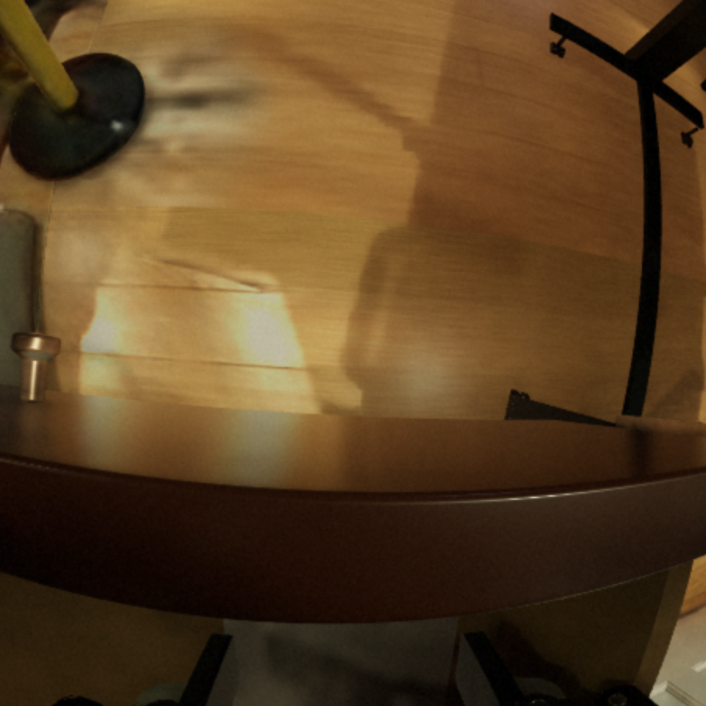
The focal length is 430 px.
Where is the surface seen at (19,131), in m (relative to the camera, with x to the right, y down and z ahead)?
(-0.736, -0.492, 0.664)

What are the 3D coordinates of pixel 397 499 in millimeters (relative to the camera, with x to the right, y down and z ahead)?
(5, 15, 41)

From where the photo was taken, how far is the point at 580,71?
953mm

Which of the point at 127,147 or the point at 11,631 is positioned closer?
the point at 11,631

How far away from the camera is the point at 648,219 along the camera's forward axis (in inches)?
32.18

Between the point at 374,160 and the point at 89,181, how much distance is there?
60.8cm

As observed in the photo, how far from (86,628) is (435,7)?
1346 mm

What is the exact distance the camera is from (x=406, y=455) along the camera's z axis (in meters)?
0.07

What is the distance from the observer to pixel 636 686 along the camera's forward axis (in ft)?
0.23

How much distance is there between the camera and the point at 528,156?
0.89m

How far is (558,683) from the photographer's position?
96mm

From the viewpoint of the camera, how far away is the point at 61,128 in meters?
0.68

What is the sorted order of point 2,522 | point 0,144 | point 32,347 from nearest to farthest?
1. point 2,522
2. point 32,347
3. point 0,144

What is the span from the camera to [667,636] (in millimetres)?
70

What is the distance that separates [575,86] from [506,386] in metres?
0.88

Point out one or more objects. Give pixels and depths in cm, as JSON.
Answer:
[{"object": "barrier post", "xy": [69, 139], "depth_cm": 68.3}]

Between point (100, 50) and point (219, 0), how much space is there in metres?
0.33

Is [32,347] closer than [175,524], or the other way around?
[175,524]
